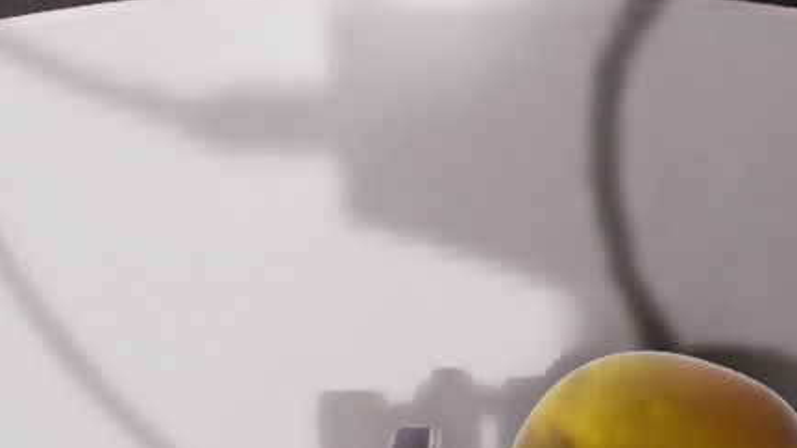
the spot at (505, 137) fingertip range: 0.065m
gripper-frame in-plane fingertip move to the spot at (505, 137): 0.031m to the left, 0.050m up
